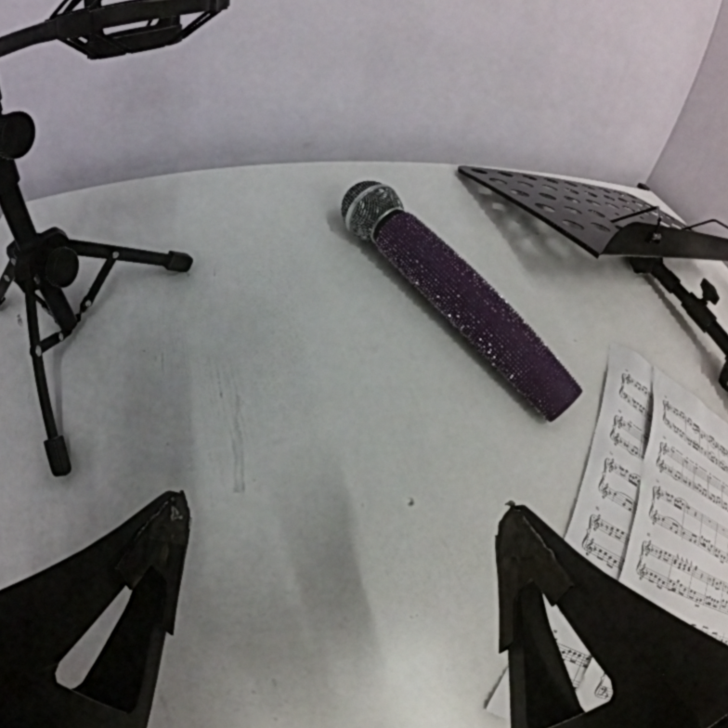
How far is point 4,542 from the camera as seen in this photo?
0.13m

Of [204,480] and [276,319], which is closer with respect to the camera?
[204,480]

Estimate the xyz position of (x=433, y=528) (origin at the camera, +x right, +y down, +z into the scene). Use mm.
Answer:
(37, 87, 192)

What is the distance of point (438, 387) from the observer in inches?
9.66

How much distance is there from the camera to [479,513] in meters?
0.20

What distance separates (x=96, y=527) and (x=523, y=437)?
25.2 centimetres

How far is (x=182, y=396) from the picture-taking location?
21.0cm

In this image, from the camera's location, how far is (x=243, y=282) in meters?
0.27

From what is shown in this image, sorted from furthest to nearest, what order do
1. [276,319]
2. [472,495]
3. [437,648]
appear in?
1. [276,319]
2. [472,495]
3. [437,648]

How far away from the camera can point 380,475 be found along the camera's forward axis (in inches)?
8.09

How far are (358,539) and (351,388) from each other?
90mm

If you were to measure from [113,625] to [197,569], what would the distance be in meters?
0.06

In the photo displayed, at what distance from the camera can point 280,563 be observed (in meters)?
0.17

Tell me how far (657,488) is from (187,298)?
368 millimetres

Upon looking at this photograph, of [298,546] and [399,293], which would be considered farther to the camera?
[399,293]

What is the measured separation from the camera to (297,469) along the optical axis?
200mm

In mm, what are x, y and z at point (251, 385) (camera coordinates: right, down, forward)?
(-66, 14, 223)
